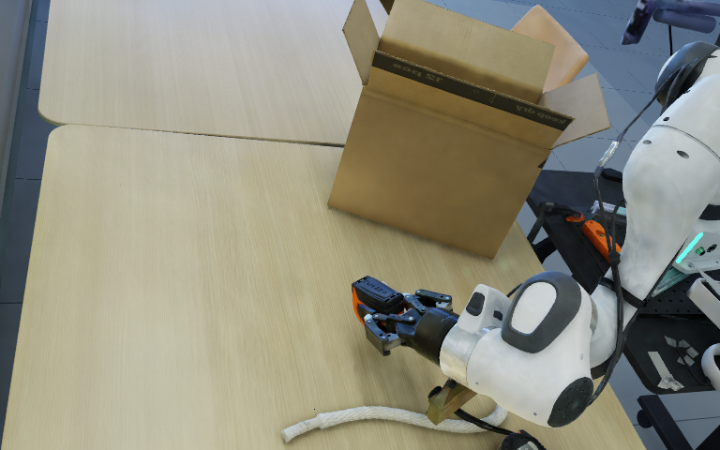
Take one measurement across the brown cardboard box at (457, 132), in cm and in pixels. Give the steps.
True span ~ 43.0 cm
Edge pixels: (423, 237), (494, 25)
Span in pixels = sqrt((494 - 423)**2 + (237 - 25)**2) = 224 px
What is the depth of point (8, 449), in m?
0.849
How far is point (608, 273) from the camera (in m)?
0.961
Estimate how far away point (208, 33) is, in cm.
174.4
